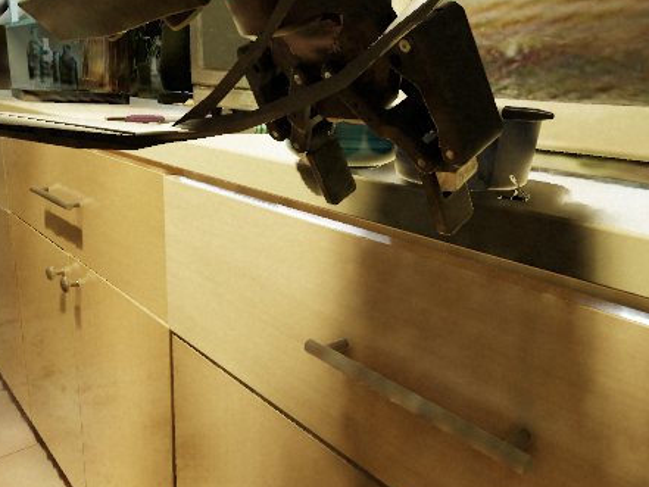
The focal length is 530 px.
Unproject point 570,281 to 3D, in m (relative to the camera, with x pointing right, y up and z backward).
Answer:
(0.149, -0.023, -0.320)

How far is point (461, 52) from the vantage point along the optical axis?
202mm

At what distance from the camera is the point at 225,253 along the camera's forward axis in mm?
572

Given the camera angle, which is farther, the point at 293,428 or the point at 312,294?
the point at 293,428

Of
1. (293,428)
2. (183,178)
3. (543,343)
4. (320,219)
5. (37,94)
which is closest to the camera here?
(543,343)

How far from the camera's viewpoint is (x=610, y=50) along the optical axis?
40.5 centimetres

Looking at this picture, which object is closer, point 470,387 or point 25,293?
point 470,387

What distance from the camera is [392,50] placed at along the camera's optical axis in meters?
0.20

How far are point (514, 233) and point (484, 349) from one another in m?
0.08

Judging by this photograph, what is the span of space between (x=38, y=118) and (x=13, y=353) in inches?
61.32

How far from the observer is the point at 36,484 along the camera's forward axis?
1378mm

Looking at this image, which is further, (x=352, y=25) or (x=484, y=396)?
(x=484, y=396)

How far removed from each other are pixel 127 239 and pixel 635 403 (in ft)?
2.21

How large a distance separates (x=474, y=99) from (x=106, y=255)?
29.82 inches

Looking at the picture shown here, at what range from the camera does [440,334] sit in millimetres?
373

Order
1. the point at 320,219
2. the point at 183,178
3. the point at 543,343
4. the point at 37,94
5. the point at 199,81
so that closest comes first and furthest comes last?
1. the point at 543,343
2. the point at 320,219
3. the point at 183,178
4. the point at 199,81
5. the point at 37,94

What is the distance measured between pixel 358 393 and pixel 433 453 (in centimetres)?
8.0

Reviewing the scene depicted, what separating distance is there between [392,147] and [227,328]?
0.935 feet

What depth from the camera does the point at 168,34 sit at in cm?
144.1

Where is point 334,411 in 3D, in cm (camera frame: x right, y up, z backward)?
(1.0, -14.8, -47.5)

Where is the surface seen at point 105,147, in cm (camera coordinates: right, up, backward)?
(-5.6, 2.5, -13.9)

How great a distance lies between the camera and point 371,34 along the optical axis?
8.48 inches

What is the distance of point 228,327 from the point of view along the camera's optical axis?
0.59 meters
